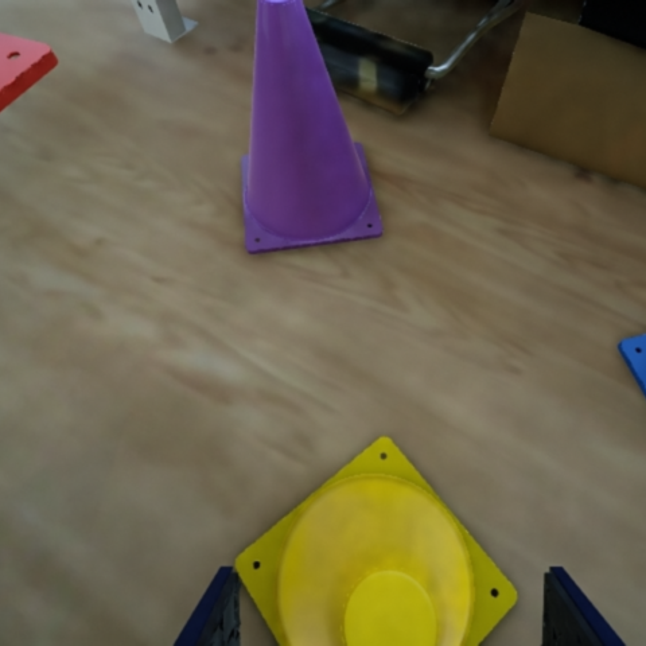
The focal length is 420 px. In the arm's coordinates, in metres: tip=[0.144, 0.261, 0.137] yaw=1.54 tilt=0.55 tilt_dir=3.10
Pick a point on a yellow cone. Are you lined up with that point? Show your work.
Yellow cone: pixel (349, 551)
Spot straight below the gripper: (375, 575)
Gap right in the picture ~ -0.012 m
Gap up in the picture ~ 0.016 m
Picture right, in the arm's axes = (cos(yaw), sin(yaw)) = (cos(1.54), sin(1.54)) = (0.031, 1.000)
Picture up, in the arm's axes = (-sin(yaw), cos(yaw)) = (-1.000, 0.031)
Move = gap right * picture right + gap up * picture up = -0.012 * (0.031, 1.000) + 0.016 * (-1.000, 0.031) = (-0.016, -0.012) m
Goal = tip + move = (0.144, 0.261) + (-0.016, -0.012) = (0.128, 0.249) m
Length of the move = sqrt((-0.016)**2 + (-0.012)**2) = 0.02000 m
Lined up (within 0.02 m)? 0.02000 >= 0.02, so no
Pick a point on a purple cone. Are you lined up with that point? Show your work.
Purple cone: pixel (291, 199)
Spot straight below the gripper: (375, 575)
Gap right in the picture ~ -0.069 m
Gap up in the picture ~ 0.277 m
Picture right, in the arm's axes = (cos(yaw), sin(yaw)) = (cos(1.54), sin(1.54)) = (0.031, 1.000)
Picture up, in the arm's axes = (-sin(yaw), cos(yaw)) = (-1.000, 0.031)
Move = gap right * picture right + gap up * picture up = -0.069 * (0.031, 1.000) + 0.277 * (-1.000, 0.031) = (-0.279, -0.060) m
Goal = tip + move = (0.144, 0.261) + (-0.279, -0.060) = (-0.135, 0.201) m
Length of the move = sqrt((-0.279)**2 + (-0.060)**2) = 0.285 m
Lined up (within 0.02 m)? 0.285 >= 0.02, so no
